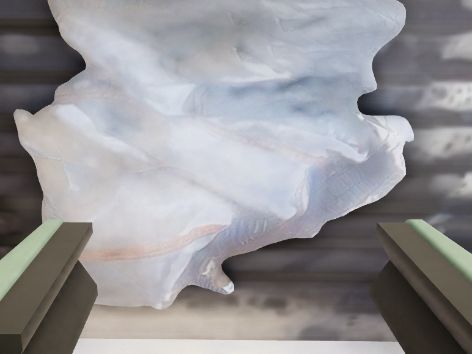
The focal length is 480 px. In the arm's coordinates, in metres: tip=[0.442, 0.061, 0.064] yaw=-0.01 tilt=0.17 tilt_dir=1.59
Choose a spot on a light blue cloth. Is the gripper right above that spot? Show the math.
Light blue cloth: at (227, 67)
Going straight down, the gripper lands at: (225, 203)
Offset right in the image ~ -0.001 m
Offset up in the image ~ 0.053 m
Image right, in the arm's axes = (cos(yaw), sin(yaw)) = (cos(-0.01), sin(-0.01)) = (1.000, -0.010)
Image up, in the arm's axes = (-sin(yaw), cos(yaw)) = (0.010, 1.000)
Move = offset right * image right + offset up * image up = -0.001 * (1.000, -0.010) + 0.053 * (0.010, 1.000) = (0.000, 0.053) m
Target = tip + move = (0.442, 0.061) + (0.000, 0.053) = (0.442, 0.114) m
Distance to move = sqrt(0.000**2 + 0.053**2) = 0.053 m
Lined up (within 0.02 m)? 0.053 >= 0.02, so no
